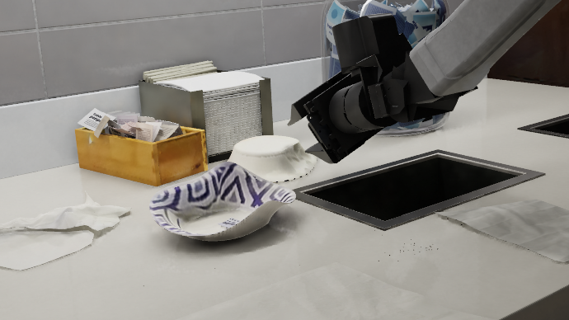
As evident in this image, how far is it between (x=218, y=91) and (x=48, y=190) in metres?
0.27

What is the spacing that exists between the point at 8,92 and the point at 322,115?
1.565 ft

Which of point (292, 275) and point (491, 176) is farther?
point (491, 176)

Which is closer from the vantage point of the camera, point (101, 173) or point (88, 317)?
point (88, 317)

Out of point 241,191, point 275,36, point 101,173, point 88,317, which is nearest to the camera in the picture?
point 88,317

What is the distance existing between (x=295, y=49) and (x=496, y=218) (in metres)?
0.67

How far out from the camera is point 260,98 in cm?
113.9

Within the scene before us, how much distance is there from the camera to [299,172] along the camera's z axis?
3.354 ft

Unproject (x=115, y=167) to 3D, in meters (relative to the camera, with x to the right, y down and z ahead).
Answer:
(-0.238, 0.011, 1.060)

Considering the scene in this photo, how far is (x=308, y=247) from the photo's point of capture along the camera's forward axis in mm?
771

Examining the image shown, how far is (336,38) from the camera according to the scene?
82.8 centimetres

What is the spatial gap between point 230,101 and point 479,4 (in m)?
0.51

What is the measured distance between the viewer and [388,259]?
2.400 feet

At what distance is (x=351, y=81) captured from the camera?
919 millimetres

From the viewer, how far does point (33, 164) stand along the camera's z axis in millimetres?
1113

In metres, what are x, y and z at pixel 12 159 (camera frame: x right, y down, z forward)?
(-0.393, -0.001, 1.093)

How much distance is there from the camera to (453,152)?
1.10m
